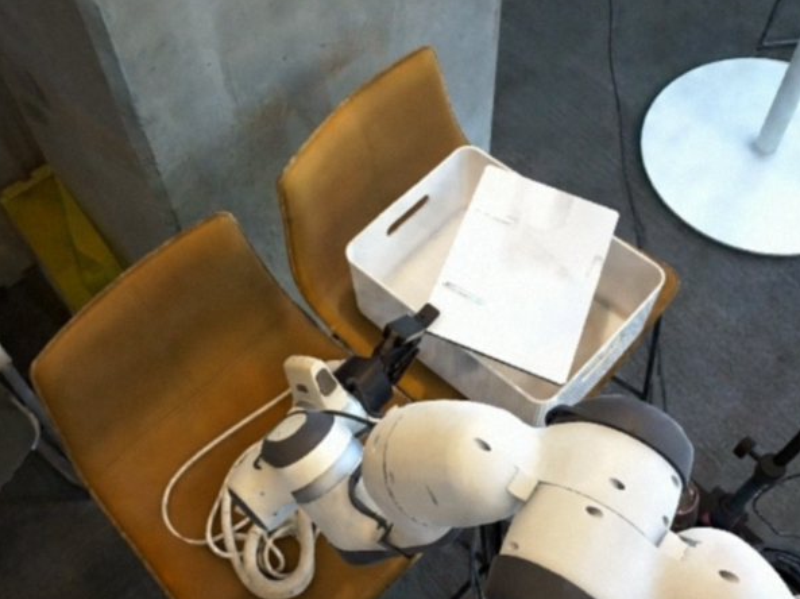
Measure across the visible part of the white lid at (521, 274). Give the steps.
Real size: about 19.7 cm
Edge pixels: (451, 248), (592, 300)
Size in the image = sqrt((592 - 451)^2 + (300 - 248)^2) = 150 px
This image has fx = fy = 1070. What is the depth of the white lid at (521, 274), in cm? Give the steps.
Depth = focal length * real size / size in the image = 1070 * 19.7 / 150 = 140.5 cm
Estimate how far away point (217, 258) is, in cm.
152.5
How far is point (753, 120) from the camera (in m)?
2.695
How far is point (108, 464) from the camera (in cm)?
155.9
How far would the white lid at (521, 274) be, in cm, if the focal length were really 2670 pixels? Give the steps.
Depth = focal length * real size / size in the image = 2670 * 19.7 / 150 = 350.7 cm
